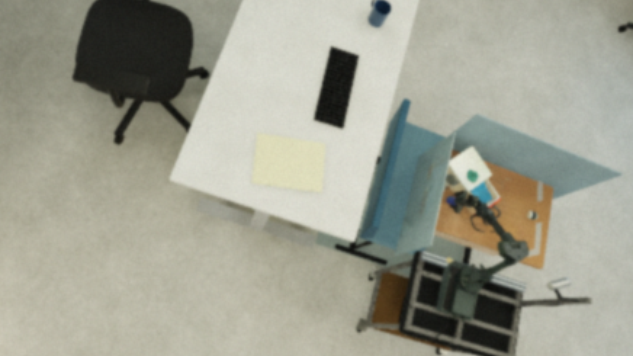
The real width of the computer keyboard is about thirteen centimetres.
